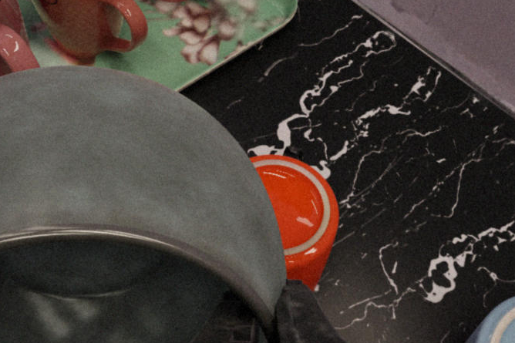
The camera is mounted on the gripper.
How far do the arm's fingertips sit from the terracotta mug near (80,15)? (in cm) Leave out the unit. 41.3
